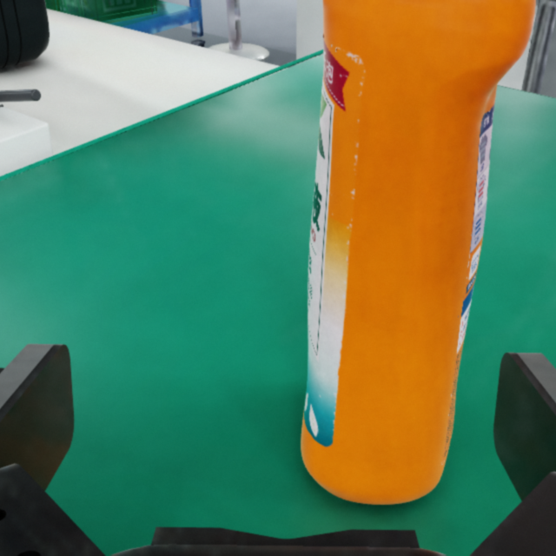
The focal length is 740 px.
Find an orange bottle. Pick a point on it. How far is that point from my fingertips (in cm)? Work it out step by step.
Where the fingertips would meet: at (286, 380), depth ≈ 15.3 cm
Orange bottle: at (401, 281), depth ≈ 26.7 cm
Forward = object depth - fingertip depth = 26.7 - 15.3 = 11.4 cm
Right of the fingertips ≈ 3.9 cm
Down from the fingertips ≈ -2.0 cm
Straight-line distance = √(forward² + right² + down²) = √(11.4² + 3.9² + (-2.0)²) = 12.2 cm
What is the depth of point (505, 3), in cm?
22.2
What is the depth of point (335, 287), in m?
0.280
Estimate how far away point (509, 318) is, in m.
0.475
